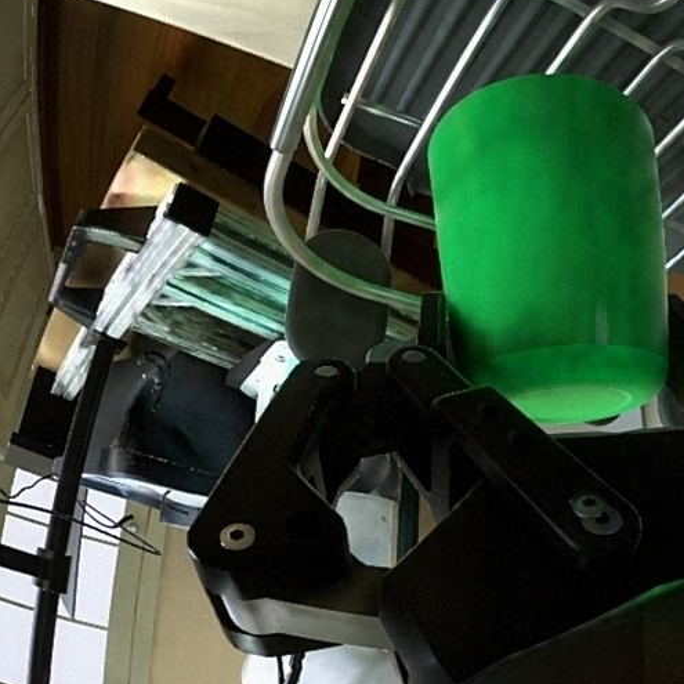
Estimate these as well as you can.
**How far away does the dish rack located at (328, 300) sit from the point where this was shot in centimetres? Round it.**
20 centimeters.

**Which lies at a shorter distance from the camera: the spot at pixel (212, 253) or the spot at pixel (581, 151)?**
The spot at pixel (581, 151).

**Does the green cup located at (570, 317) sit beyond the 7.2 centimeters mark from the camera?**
Yes.

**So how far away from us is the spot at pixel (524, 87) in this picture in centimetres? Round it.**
13 centimeters.

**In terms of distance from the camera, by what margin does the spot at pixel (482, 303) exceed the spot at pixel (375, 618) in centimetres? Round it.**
6 centimeters.

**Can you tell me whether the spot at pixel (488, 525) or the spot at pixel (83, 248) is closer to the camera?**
The spot at pixel (488, 525).

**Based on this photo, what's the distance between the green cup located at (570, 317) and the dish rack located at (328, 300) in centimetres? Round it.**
10 centimeters.

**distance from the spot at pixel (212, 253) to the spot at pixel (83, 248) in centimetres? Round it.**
13 centimeters.

